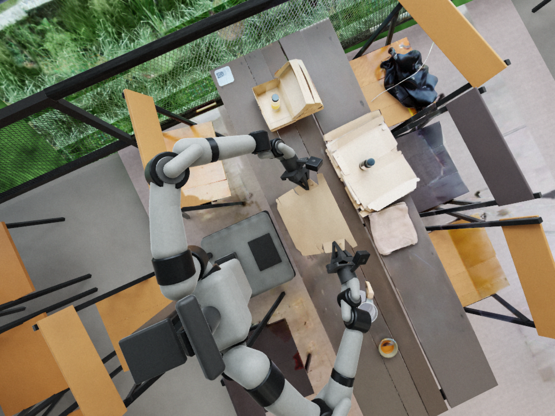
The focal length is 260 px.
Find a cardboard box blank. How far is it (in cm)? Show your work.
Position in the image: (317, 220)
Edges: (297, 186), (329, 252)
Apparent size = sqrt((329 - 297)**2 + (252 - 186)**2) = 73 px
Real size ~ 26.6 cm
Depth = focal length * real size / apparent size = 260 * 26.6 / 73 = 94.7 cm
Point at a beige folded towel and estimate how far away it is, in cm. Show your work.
Position in the image: (389, 228)
Edges: (385, 208), (399, 248)
Apparent size = sqrt((399 - 385)**2 + (248 - 208)**2) = 42 px
Real size ~ 18.6 cm
Depth = focal length * real size / apparent size = 260 * 18.6 / 42 = 115.1 cm
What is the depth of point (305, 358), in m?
1.80
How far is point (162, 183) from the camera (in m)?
0.58
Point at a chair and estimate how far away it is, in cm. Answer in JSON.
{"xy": [476, 270], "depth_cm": 138.8}
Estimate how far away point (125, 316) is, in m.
1.40
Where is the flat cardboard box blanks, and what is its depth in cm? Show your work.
Position in the image: (369, 138)
Edges: (354, 130), (395, 200)
Apparent size = sqrt((395 - 354)**2 + (200 - 130)**2) = 81 px
Real size ~ 35.2 cm
Depth = focal length * real size / apparent size = 260 * 35.2 / 81 = 113.0 cm
